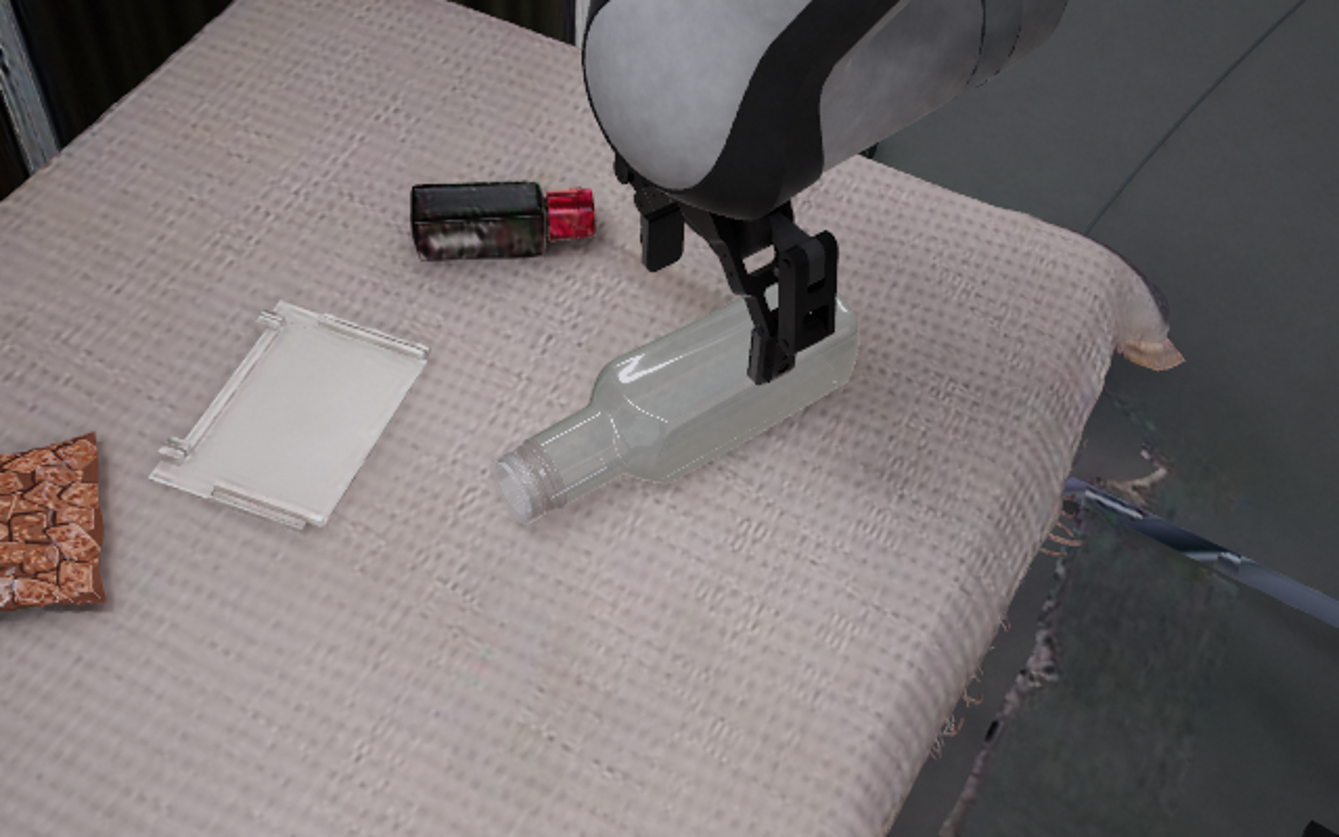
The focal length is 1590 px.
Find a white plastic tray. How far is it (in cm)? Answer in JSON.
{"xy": [243, 459], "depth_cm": 84.7}
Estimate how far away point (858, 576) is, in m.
0.818
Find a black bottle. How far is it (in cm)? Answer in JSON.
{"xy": [457, 208], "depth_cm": 92.5}
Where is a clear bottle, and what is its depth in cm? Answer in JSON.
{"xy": [641, 432], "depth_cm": 80.7}
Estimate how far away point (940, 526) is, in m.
0.839
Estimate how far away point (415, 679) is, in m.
0.772
